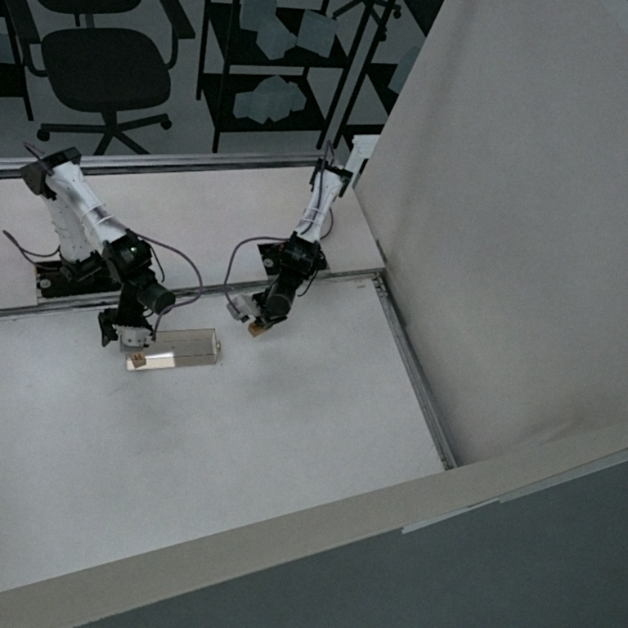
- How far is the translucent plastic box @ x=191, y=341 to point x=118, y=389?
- Approximately 0.7 feet
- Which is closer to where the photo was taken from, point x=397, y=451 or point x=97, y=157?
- Point x=397, y=451
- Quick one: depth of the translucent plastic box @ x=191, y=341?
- Approximately 4.7 feet
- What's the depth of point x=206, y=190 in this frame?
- Approximately 5.6 feet
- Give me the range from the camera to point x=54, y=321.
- Approximately 4.4 feet
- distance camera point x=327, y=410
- Approximately 4.7 feet
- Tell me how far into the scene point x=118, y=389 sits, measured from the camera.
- Approximately 4.3 feet
